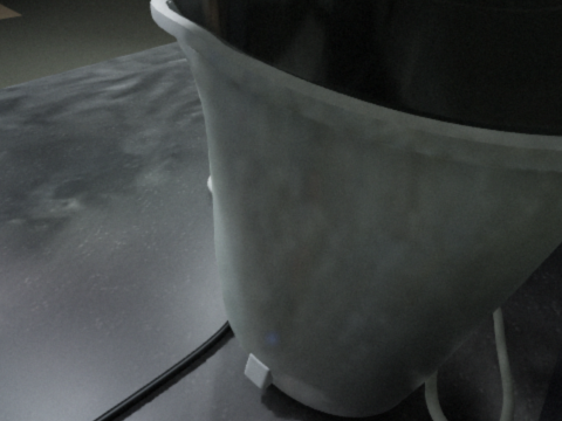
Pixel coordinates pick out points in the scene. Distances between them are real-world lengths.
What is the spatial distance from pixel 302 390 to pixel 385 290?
95 mm

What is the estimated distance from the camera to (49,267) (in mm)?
271

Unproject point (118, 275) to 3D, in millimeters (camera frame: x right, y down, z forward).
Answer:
(-115, 46, 271)

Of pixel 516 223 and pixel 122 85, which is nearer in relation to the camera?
pixel 516 223

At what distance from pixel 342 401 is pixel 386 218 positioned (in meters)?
0.124

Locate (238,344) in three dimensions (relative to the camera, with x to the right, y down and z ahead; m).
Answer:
(-0.027, 0.084, 0.240)

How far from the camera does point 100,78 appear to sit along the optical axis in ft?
1.644

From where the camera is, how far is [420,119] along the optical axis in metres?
0.086

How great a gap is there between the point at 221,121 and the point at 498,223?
0.082m

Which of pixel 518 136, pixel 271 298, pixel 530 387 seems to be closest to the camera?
pixel 518 136

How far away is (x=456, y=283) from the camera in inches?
4.56

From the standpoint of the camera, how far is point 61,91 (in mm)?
467

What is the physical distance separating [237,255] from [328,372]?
0.215 feet

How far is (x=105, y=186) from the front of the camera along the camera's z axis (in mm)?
342

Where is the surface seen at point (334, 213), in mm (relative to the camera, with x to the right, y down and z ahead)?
(14, 1, 105)

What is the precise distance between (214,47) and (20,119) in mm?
408

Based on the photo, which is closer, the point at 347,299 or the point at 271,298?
the point at 347,299

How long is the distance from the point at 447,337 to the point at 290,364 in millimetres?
68

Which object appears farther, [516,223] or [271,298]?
[271,298]

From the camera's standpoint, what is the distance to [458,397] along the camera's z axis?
227 mm

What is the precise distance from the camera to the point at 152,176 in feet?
1.178

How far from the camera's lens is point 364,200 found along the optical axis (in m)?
0.099

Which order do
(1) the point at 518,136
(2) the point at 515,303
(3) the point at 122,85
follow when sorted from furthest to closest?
(3) the point at 122,85 > (2) the point at 515,303 > (1) the point at 518,136
